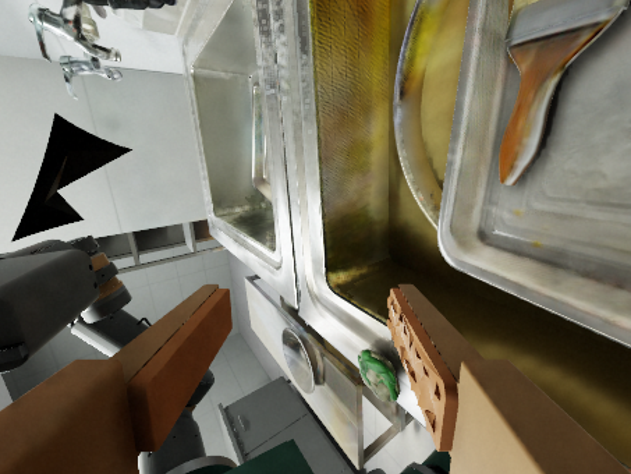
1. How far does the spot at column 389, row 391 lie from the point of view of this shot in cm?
25.8
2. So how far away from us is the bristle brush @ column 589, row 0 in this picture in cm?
16.1
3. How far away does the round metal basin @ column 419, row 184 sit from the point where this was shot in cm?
30.5
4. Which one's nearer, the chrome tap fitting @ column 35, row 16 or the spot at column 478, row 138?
spot at column 478, row 138
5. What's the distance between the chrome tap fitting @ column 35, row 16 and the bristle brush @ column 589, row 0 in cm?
60.7
